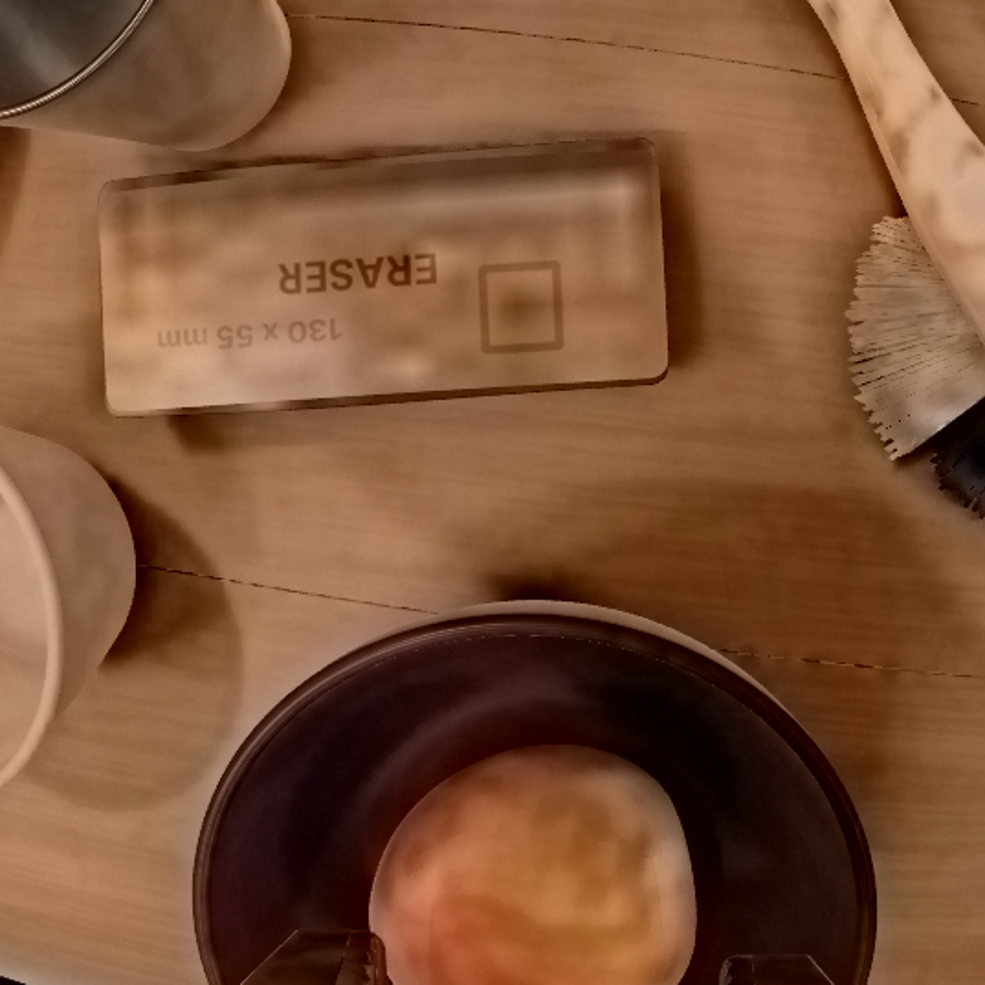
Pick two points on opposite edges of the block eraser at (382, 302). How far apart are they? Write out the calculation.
Actual size ~ 5.5 cm
Edge pixels: (372, 158), (390, 403)
Size in pixels = sqrt((390 - 372)**2 + (403 - 158)**2) = 246 px
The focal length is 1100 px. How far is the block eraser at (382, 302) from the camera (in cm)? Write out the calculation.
Depth = focal length * actual size / size in pixels = 1100 * 5.5 / 246 = 24.6 cm
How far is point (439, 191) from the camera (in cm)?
23.5
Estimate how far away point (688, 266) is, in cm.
26.6
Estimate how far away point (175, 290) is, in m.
0.238
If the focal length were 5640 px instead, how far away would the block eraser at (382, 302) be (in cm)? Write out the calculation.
Depth = focal length * actual size / size in pixels = 5640 * 5.5 / 246 = 126.1 cm
